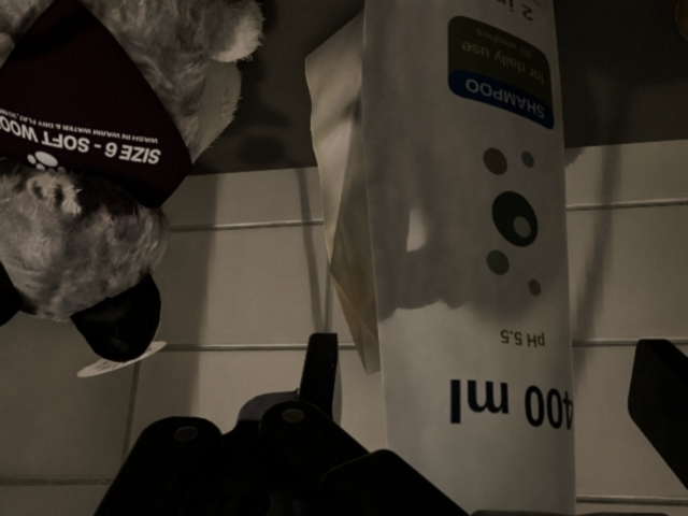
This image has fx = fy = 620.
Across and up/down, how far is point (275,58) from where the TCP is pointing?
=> 6.9 centimeters to the left, then 7.6 centimeters up
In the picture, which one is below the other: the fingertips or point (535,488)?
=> point (535,488)
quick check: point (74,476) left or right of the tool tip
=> left
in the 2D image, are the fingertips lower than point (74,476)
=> no
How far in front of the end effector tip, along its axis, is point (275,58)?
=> 14.1 centimeters
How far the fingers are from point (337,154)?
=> 10.3 centimeters
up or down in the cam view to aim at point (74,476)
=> down
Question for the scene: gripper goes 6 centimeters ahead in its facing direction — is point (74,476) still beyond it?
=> yes
